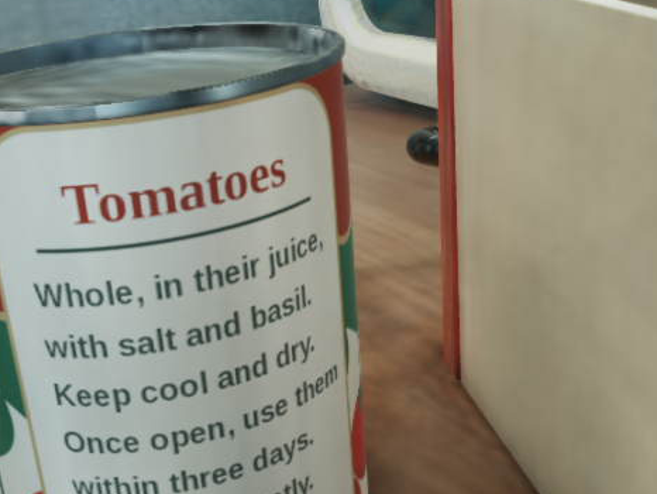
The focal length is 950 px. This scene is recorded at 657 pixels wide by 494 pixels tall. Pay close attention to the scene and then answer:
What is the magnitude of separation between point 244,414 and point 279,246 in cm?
2.3

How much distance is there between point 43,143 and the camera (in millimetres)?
107

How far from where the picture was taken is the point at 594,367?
5.40 inches

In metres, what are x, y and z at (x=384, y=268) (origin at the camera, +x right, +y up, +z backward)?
(0.015, -0.006, -0.268)

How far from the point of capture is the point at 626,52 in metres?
0.116

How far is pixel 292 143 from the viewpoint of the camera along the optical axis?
0.118 m

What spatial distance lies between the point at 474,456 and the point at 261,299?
2.99 inches

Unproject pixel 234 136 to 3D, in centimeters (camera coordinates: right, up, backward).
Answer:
(-1.1, 1.3, -11.2)

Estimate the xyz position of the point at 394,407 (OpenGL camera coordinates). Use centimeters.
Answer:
(1.3, -3.3, -19.8)

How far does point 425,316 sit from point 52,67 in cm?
11.6

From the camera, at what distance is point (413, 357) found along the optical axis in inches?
8.56

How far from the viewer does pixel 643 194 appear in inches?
4.59

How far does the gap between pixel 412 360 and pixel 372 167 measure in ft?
0.517

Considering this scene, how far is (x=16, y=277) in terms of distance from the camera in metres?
0.114

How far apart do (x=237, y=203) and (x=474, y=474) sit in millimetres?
84

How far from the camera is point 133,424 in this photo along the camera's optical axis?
0.120 metres

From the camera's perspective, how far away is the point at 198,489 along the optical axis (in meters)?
0.125
